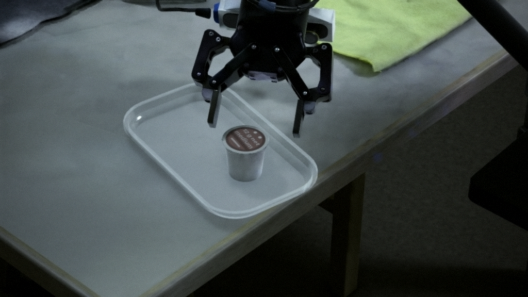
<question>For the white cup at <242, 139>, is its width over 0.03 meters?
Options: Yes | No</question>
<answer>Yes</answer>
